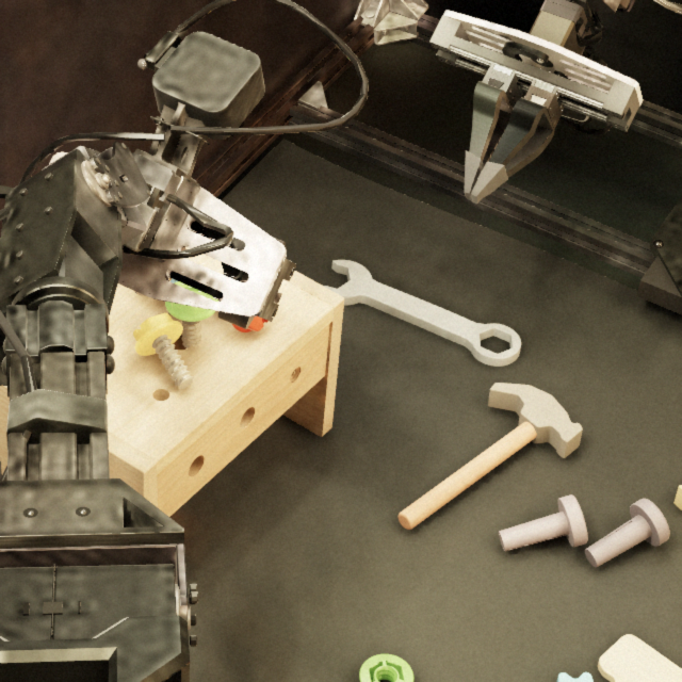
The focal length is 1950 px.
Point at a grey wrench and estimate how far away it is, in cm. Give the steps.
Position in the image: (459, 326)
Opposite edges: (347, 282), (518, 355)
Apparent size = √((518 − 347)² + (355 − 282)²) = 186 px
Real size ≈ 14.4 cm
Depth = focal length × real size ÷ apparent size = 1950 × 14.4 ÷ 186 = 151.0 cm
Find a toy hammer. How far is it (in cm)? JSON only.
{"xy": [534, 427], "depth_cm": 138.0}
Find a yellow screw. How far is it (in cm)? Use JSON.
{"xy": [159, 328], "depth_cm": 122.2}
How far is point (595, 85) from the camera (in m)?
1.376
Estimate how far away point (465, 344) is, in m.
1.457
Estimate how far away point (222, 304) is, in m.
1.064
